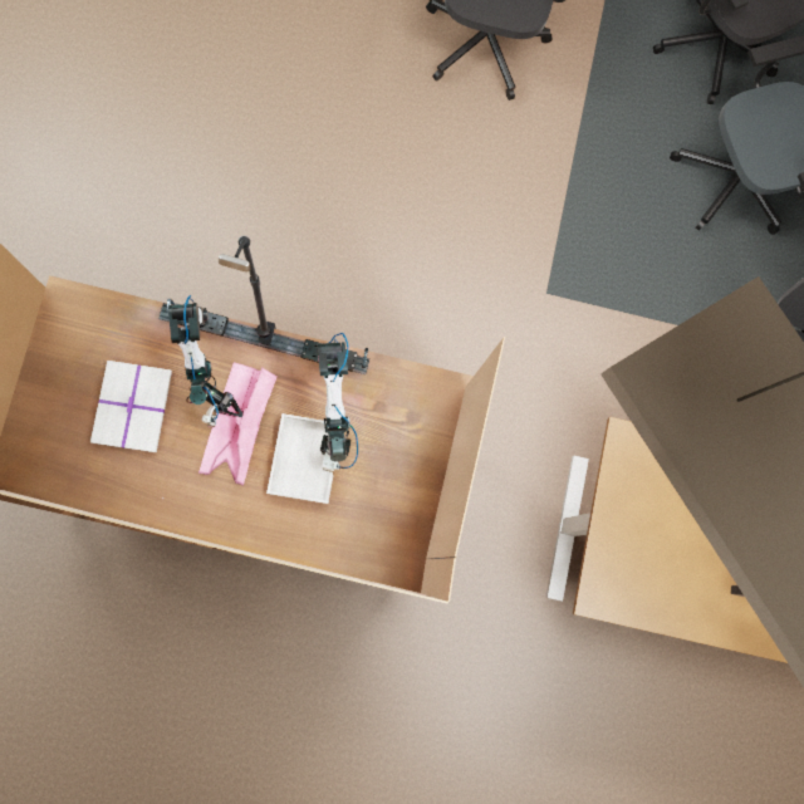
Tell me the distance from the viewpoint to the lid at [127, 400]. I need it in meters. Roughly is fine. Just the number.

3.2

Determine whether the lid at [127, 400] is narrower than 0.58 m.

Yep.

